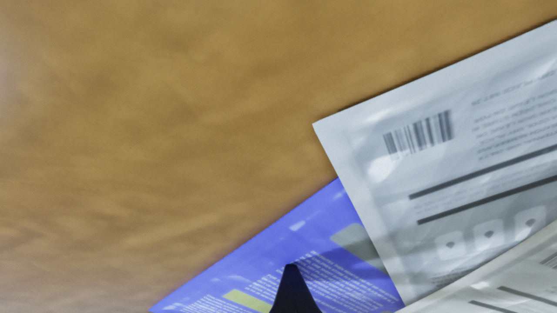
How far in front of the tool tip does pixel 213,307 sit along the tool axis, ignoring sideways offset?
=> That'd be 1.0 cm.
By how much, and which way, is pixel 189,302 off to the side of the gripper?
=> Best guess: 5.6 cm left.
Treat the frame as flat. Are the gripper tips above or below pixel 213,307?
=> In the frame, the gripper tips are above pixel 213,307.
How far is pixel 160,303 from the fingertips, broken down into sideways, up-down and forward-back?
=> Go 7.3 cm left, 3.7 cm down and 1.1 cm forward.
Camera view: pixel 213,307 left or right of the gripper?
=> Left for pixel 213,307.
